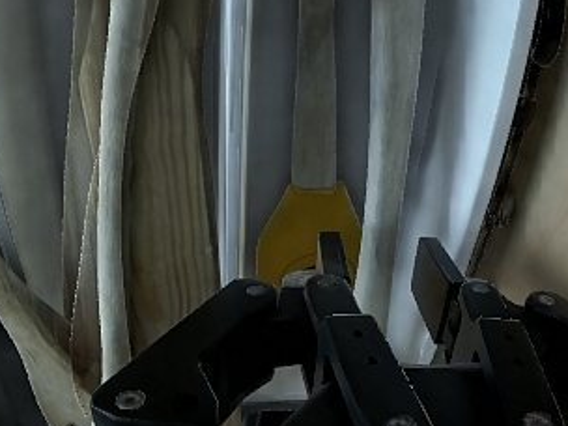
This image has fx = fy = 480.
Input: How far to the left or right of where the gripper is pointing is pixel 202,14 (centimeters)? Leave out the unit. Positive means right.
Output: -6.1
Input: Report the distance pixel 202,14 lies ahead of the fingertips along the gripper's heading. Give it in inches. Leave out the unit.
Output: 0.2
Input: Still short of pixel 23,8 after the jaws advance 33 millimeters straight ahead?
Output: No.
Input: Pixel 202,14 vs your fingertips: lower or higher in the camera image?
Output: Higher.
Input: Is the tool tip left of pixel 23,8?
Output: No.
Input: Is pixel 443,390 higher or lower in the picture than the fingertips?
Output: Lower.
